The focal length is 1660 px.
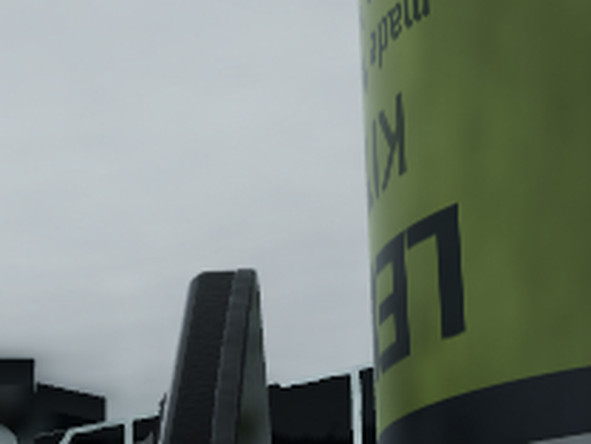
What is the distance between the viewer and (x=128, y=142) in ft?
1.106

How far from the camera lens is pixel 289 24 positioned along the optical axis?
285 mm

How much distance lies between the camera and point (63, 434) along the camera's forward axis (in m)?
0.622

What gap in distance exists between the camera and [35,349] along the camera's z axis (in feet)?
1.641

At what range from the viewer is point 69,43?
0.953 feet

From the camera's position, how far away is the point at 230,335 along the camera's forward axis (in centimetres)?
14.1

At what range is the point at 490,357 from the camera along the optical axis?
0.444 ft

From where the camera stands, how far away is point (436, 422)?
0.458ft

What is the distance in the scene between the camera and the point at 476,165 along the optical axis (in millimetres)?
141
